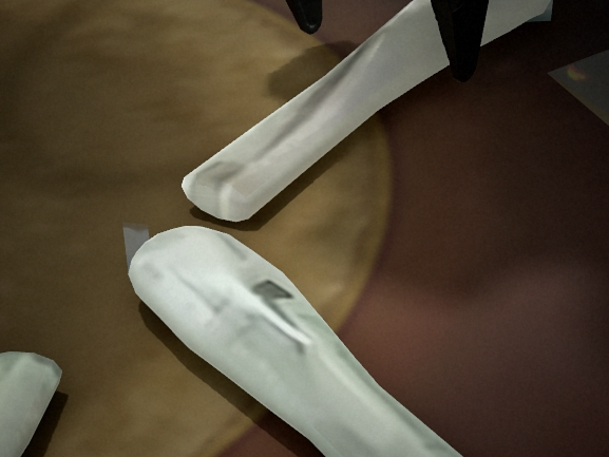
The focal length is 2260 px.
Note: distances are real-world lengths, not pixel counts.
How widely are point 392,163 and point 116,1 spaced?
0.512 ft

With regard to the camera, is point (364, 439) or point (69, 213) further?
point (69, 213)

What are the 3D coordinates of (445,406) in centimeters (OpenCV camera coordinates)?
(3.5, 4.4, 55.5)

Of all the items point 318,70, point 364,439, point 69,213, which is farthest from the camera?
point 318,70

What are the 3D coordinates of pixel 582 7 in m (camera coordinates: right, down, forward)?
(0.088, -0.070, 0.715)

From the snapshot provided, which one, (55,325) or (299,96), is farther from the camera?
(299,96)

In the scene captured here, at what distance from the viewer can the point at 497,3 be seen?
27.18 inches

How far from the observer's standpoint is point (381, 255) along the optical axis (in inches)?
24.22

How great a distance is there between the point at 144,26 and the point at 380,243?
16.5cm

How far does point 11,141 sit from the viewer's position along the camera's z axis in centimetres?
69.9

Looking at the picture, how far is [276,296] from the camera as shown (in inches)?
22.70

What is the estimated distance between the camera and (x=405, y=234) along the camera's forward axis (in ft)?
2.041

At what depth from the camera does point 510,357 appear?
0.568m

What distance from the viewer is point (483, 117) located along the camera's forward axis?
0.668 meters

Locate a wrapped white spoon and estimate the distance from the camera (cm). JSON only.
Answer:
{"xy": [355, 93], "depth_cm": 66.8}

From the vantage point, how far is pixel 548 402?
551mm

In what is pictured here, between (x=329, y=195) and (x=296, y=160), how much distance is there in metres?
0.014

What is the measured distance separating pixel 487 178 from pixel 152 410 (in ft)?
0.418
